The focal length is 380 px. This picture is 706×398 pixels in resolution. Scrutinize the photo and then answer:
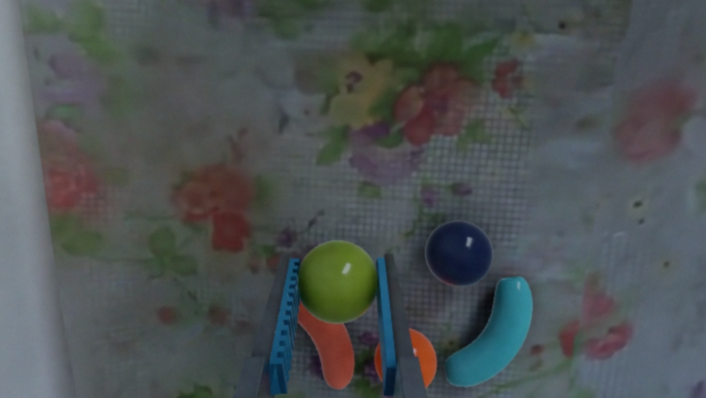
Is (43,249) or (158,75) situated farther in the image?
(43,249)

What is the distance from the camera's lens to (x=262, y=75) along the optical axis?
7.84 inches

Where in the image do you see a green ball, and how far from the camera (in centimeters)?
(337, 286), 13.6 centimeters

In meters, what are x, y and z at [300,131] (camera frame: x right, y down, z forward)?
(-0.028, -0.036, 0.203)

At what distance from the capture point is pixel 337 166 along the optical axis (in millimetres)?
205

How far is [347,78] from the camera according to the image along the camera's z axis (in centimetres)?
19.7

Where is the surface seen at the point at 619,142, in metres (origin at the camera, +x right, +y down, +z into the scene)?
(0.134, -0.028, 0.191)

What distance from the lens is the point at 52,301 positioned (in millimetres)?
236

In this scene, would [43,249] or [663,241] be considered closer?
[663,241]

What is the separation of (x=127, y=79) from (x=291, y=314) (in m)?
0.16

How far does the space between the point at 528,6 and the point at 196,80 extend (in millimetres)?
173

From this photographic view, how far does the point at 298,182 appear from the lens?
208mm

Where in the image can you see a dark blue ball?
(453, 241)

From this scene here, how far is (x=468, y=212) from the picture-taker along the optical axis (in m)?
0.20

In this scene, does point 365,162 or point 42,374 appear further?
point 42,374

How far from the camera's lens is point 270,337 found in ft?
0.39

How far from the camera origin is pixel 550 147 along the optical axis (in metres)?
0.19

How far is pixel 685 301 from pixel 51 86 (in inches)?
13.88

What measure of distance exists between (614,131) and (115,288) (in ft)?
0.93
